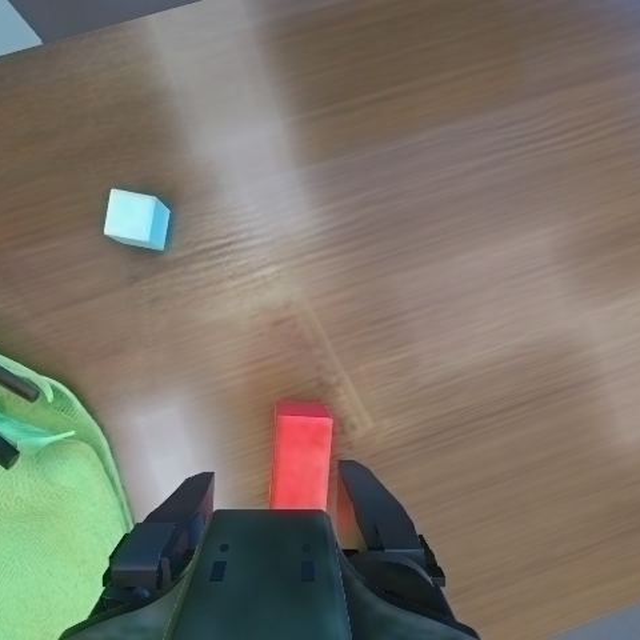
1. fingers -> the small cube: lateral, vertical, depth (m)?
The three-part move needed to put the fingertips on the small cube is 0.071 m left, 0.124 m up and 0.039 m forward.
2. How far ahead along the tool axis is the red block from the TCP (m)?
The red block lies ahead of the gripper tips, along the gripper axis, by 0.029 m.
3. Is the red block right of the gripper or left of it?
In the photo, the red block is found to the right of the gripper.
